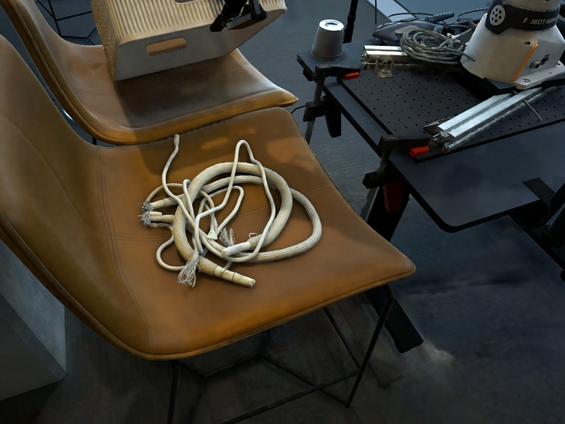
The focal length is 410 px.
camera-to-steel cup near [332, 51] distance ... 98.5cm
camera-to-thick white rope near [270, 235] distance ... 65.3cm
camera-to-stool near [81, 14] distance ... 201.7cm
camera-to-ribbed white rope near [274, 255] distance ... 62.1cm
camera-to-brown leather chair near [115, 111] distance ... 84.5cm
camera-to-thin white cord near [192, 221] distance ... 63.1cm
